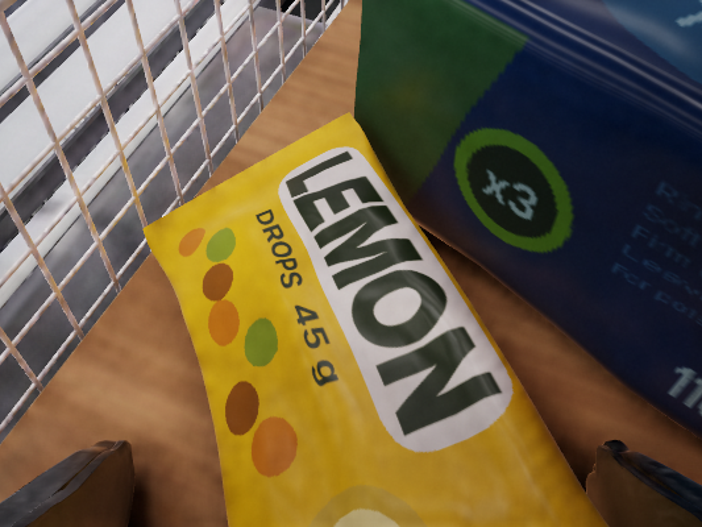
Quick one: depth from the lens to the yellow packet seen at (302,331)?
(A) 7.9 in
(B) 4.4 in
B
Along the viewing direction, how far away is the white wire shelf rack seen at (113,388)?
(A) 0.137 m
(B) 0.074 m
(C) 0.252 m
A
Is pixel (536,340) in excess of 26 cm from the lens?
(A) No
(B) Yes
A
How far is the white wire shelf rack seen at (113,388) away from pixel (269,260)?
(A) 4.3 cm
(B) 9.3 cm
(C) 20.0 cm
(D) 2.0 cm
A
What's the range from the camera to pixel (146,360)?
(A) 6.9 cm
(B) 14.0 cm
B
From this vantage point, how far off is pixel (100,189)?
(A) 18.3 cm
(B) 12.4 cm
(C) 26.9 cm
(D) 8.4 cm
A
